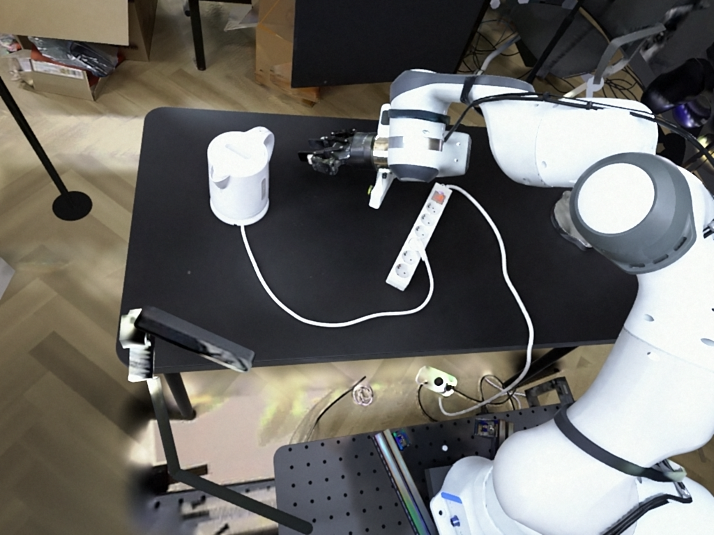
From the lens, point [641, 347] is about 448 millimeters away.
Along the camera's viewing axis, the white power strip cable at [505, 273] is 1134 millimeters out.
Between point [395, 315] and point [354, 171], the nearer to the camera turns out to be point [395, 315].
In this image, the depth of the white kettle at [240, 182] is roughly 921 millimeters.
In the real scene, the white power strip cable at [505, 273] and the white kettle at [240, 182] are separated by 683 millimeters, point to point.
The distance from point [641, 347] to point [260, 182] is 756 millimeters.
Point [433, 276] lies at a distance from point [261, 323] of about 430 millimeters.
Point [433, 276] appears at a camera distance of 1096 millimeters.
